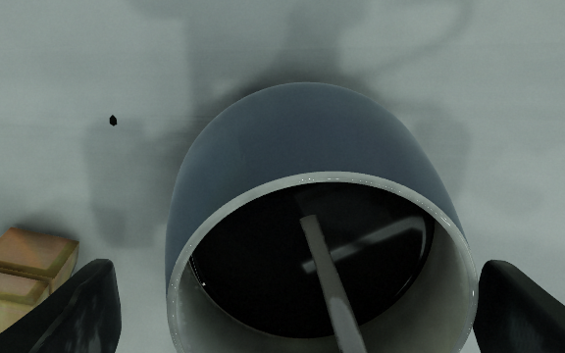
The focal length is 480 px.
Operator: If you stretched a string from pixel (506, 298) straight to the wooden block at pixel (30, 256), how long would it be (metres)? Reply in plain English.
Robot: The Euclidean distance from pixel (506, 298) to the wooden block at pixel (30, 256) measures 0.170 meters.
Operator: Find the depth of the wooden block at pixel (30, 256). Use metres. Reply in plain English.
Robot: The wooden block at pixel (30, 256) appears at a camera distance of 0.187 meters.
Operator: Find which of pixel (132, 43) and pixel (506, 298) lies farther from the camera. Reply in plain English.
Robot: In terms of distance to the camera, between pixel (132, 43) and pixel (506, 298) the larger belongs to pixel (132, 43).
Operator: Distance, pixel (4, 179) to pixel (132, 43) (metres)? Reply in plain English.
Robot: The vector from pixel (4, 179) to pixel (132, 43) has a length of 0.080 meters.
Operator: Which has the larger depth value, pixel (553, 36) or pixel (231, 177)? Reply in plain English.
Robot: Of pixel (553, 36) and pixel (231, 177), the more remote from the camera is pixel (553, 36).
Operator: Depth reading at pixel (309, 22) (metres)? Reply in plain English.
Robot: Pixel (309, 22) sits 0.176 meters from the camera.
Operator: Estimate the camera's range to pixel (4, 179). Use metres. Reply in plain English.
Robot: In this image, the depth of pixel (4, 179) is roughly 0.194 meters.
